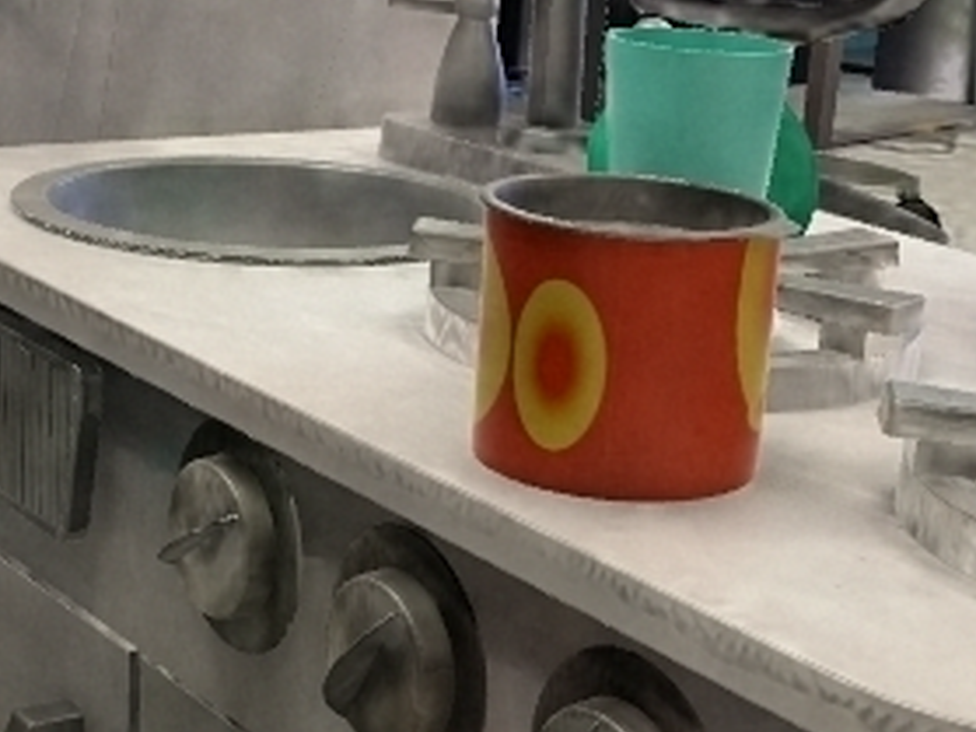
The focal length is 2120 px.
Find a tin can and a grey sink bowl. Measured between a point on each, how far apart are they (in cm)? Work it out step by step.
Tin can: at (603, 348), depth ≈ 42.9 cm
Grey sink bowl: at (274, 218), depth ≈ 76.8 cm
Difference in the image plane ≈ 11.7 cm
Depth difference = 76.8 - 42.9 = 33.9 cm
Distance = √(difference in the image plane² + depth difference²) = √(11.7² + 33.9²) = 35.9 cm
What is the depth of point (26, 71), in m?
0.772
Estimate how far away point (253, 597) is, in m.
0.514
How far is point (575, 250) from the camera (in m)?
0.426
